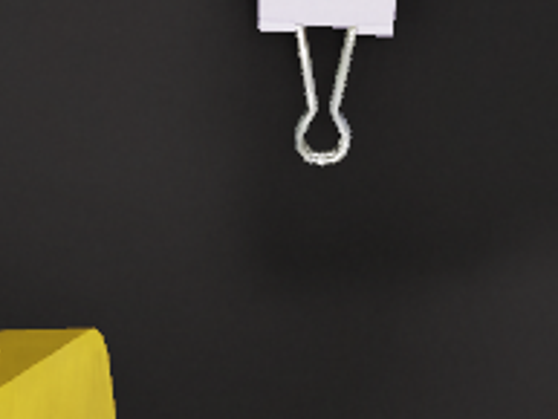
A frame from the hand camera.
Point (310, 143) — depth? 0.195 meters
Estimate, in the real 3D scene, the distance from point (117, 24) to point (99, 226). 0.034 meters
What's the as-the-crow-flies distance from point (146, 382) to point (310, 143)? 0.052 meters
Checking: how far is point (313, 18) from point (287, 125)? 0.020 meters
Which is closest to the camera between point (313, 18) and point (146, 382)? Point (313, 18)
